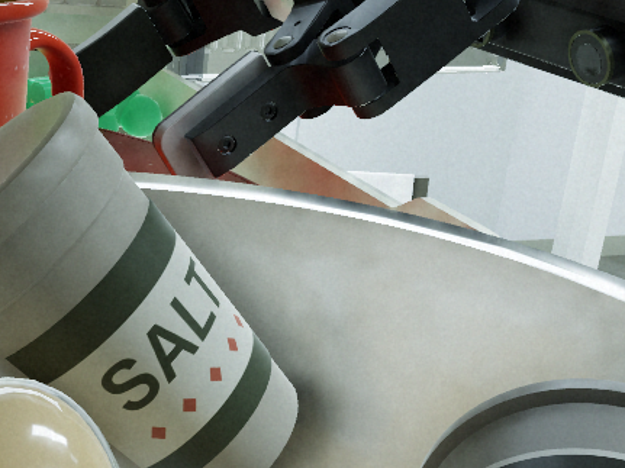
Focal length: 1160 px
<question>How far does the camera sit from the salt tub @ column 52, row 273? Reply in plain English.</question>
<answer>From where the picture was taken, the salt tub @ column 52, row 273 is about 15.8cm away.</answer>
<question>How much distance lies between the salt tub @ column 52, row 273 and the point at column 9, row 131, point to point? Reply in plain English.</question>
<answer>The actual distance between the salt tub @ column 52, row 273 and the point at column 9, row 131 is close to 3.3cm.</answer>
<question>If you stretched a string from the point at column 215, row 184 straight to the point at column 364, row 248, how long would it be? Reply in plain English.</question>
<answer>The 3D distance between the point at column 215, row 184 and the point at column 364, row 248 comes to 3.0cm.</answer>
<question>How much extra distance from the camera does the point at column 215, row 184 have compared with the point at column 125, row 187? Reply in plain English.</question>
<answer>The range offset of the point at column 215, row 184 beyond the point at column 125, row 187 is 4.1cm.</answer>
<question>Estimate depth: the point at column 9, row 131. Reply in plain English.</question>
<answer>The camera is separated from the point at column 9, row 131 by 18.1cm.</answer>
